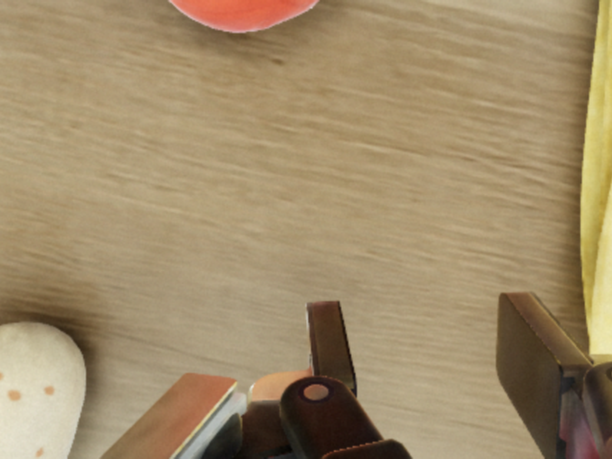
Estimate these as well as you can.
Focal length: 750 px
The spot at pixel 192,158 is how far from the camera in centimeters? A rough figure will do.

It's about 22cm away.

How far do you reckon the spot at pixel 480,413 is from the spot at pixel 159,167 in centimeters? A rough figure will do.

Around 13cm, point to point.

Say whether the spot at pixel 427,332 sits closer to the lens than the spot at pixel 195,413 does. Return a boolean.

false

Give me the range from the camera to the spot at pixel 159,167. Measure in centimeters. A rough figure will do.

Close to 22cm.

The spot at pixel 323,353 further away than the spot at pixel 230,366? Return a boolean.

false

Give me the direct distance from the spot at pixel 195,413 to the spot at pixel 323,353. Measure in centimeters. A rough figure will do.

About 4cm apart.

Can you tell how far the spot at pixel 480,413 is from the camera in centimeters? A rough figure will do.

25cm.

